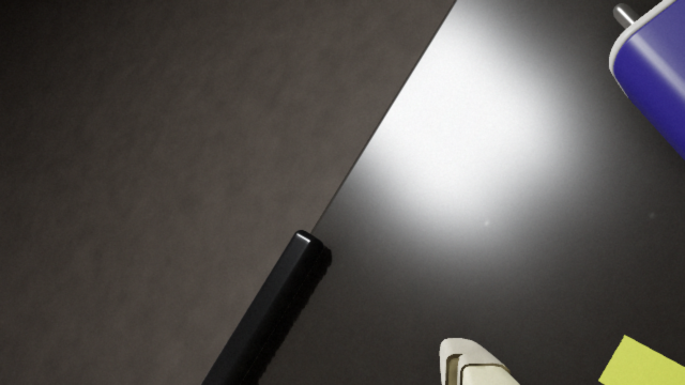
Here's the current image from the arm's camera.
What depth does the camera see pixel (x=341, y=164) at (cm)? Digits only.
131.9

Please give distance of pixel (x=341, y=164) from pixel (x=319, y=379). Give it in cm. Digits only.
108.9

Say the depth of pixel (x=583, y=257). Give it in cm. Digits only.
20.2

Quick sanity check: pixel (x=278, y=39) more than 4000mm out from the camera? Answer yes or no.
no

